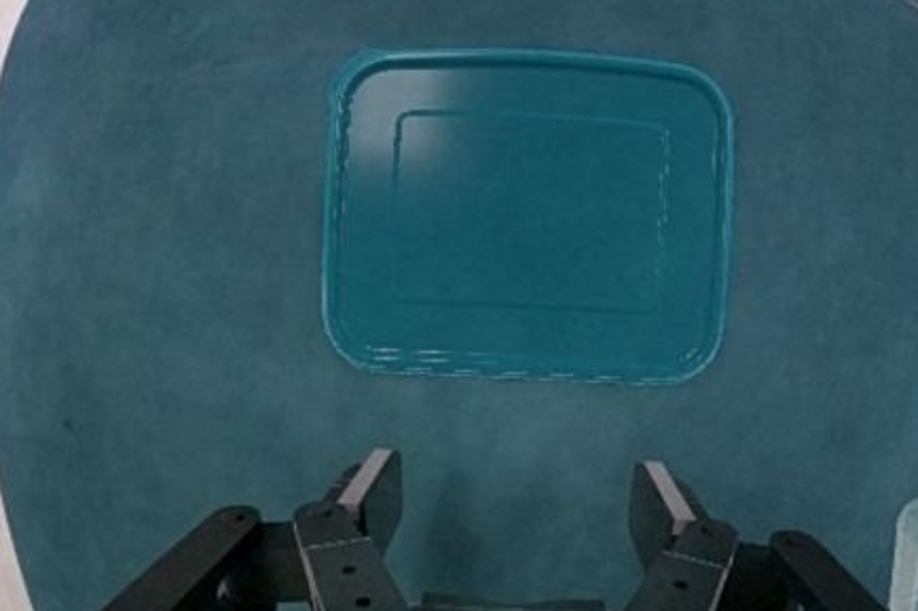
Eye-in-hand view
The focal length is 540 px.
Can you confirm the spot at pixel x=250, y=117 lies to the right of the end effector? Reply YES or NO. NO
